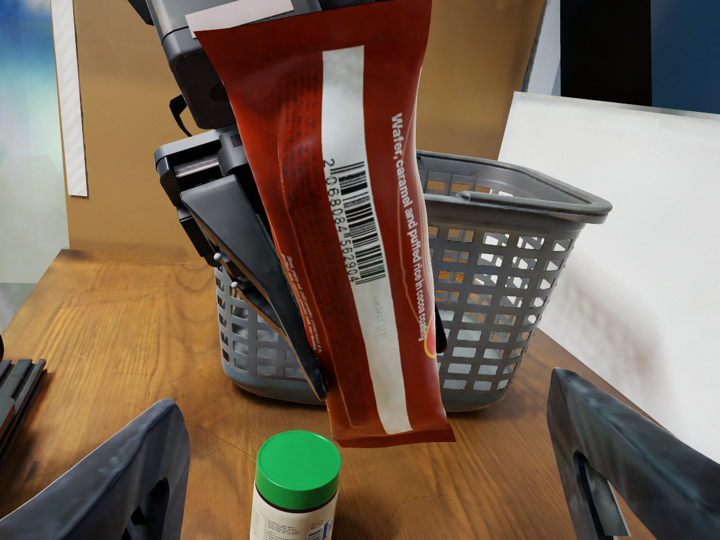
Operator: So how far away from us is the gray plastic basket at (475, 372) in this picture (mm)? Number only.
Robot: 568
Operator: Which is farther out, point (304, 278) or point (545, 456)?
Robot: point (545, 456)
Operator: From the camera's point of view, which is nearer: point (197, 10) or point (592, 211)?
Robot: point (197, 10)
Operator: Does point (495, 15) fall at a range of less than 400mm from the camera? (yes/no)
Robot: No
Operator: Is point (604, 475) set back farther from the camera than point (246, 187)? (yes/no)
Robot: No
